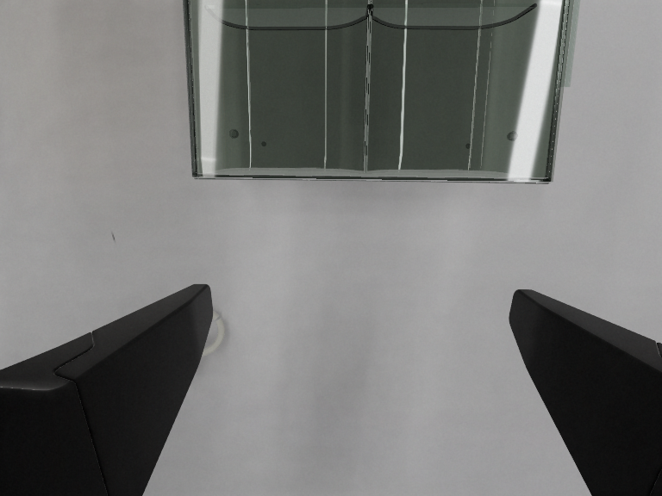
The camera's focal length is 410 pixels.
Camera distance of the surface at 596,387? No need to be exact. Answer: The depth is 3 in.
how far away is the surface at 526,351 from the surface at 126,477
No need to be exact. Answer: Close to 4 in.
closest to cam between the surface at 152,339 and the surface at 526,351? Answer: Should be the surface at 152,339.
